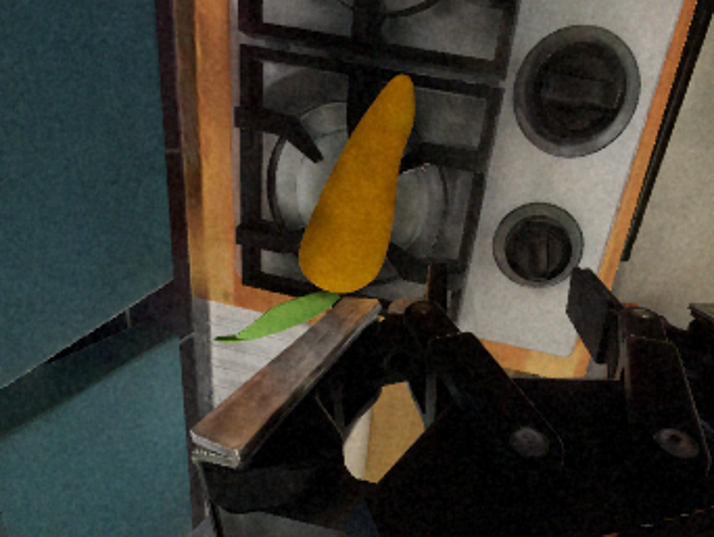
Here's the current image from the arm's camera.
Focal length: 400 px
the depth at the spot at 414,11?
Looks like 18.6 centimeters.
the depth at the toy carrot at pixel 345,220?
Looks like 18.8 centimeters.
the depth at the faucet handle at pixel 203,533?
Looks like 27.5 centimeters.
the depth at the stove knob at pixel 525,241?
Looks like 19.6 centimeters.
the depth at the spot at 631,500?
Looks like 5.7 centimeters.
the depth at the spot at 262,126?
Looks like 22.4 centimeters.
